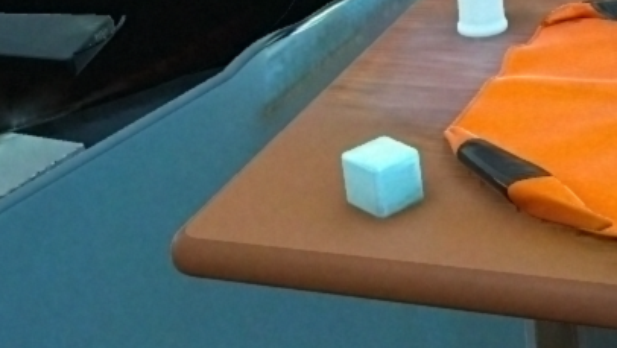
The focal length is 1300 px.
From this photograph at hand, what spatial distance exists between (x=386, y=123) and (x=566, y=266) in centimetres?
17.0

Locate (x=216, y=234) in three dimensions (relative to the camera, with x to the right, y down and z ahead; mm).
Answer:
(-40, 26, 564)

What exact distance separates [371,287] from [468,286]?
0.04 meters

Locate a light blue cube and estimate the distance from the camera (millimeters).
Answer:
(371, 172), 544 millimeters

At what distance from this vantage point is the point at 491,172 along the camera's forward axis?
0.55 meters

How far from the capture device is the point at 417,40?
0.74m

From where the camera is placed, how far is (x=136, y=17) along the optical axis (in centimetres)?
125.4

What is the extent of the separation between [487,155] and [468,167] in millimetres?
14

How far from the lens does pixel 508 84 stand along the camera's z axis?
650 mm

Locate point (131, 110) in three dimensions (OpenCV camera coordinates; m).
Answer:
(-0.173, -0.062, 1.281)

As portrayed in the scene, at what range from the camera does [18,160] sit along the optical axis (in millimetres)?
1186

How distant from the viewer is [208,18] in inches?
50.73

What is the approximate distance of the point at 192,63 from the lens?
1292 mm

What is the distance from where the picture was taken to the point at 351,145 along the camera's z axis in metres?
0.63
